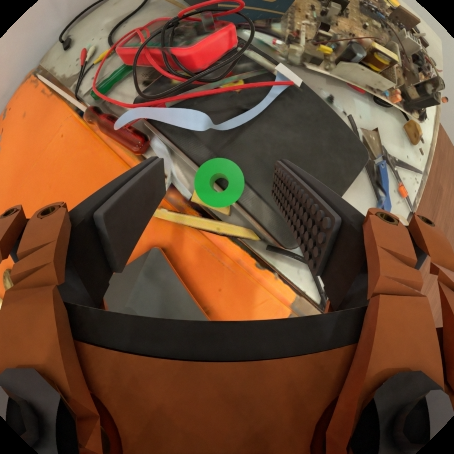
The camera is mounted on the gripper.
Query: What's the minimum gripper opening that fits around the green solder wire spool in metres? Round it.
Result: The estimated width of the green solder wire spool is 0.03m.
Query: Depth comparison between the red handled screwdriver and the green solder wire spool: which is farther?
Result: Depth comparison of the red handled screwdriver and the green solder wire spool: the farther is the red handled screwdriver.
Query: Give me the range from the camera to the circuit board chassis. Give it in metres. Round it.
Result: The circuit board chassis has a depth from the camera of 0.16m.
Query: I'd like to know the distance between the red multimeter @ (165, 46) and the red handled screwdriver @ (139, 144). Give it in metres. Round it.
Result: The red multimeter @ (165, 46) and the red handled screwdriver @ (139, 144) are 0.10m apart.
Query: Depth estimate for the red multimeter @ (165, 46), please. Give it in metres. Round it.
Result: The red multimeter @ (165, 46) has a depth from the camera of 0.13m.
